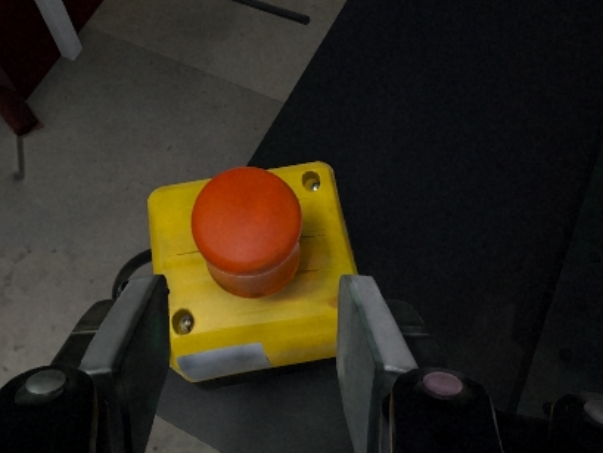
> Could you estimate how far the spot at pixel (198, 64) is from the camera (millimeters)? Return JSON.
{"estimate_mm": 1279}
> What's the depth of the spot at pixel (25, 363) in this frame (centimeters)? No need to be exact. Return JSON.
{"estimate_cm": 100}
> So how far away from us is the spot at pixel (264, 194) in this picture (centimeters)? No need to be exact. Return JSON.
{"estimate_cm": 18}
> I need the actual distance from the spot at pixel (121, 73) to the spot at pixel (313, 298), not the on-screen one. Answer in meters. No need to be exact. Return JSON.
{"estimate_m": 1.18}
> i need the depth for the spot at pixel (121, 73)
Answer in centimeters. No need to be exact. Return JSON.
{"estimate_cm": 126}
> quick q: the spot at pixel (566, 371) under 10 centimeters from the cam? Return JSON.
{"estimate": false}
